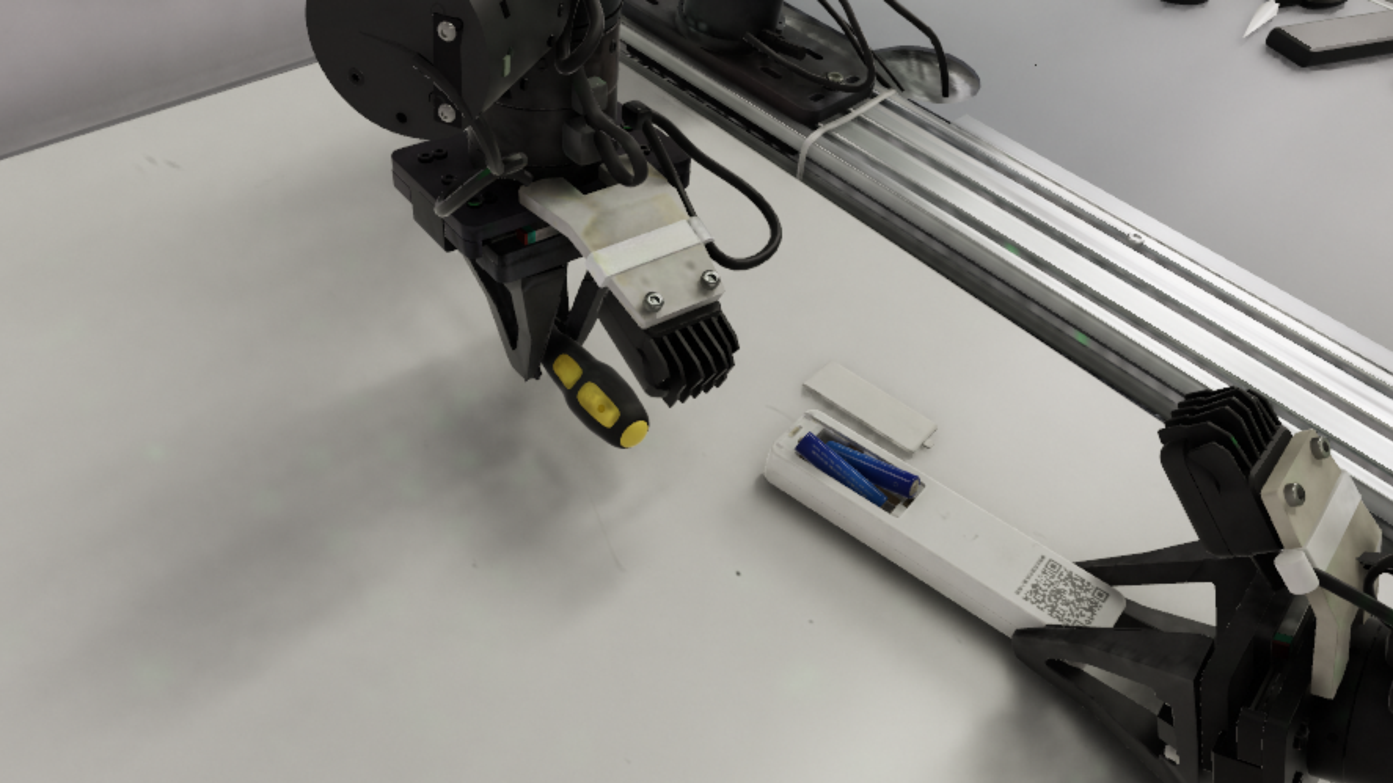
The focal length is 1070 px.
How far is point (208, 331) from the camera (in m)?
0.50
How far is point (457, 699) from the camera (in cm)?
38.9
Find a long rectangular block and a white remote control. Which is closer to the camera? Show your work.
Long rectangular block: at (1373, 32), depth ≈ 76.6 cm
White remote control: at (966, 559), depth ≈ 42.4 cm
Comparison: 42.4 < 76.6
Closer: white remote control
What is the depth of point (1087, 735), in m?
0.40
